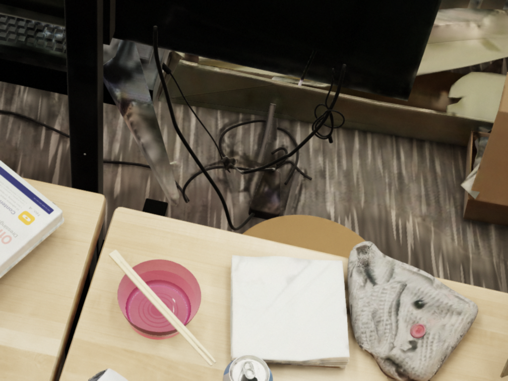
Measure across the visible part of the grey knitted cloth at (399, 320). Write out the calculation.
Actual size ≈ 18.0 cm
Edges: (347, 287), (452, 353)
Size in the image = √((452 − 347)² + (353 − 287)²) = 124 px
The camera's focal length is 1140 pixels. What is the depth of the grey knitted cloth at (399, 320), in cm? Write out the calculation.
Depth = focal length × actual size ÷ size in the image = 1140 × 18.0 ÷ 124 = 165.5 cm
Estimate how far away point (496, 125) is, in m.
2.841
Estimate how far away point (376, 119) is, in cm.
306.1
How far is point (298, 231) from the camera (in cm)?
216.4
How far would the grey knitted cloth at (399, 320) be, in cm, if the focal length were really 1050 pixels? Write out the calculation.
Depth = focal length × actual size ÷ size in the image = 1050 × 18.0 ÷ 124 = 152.4 cm
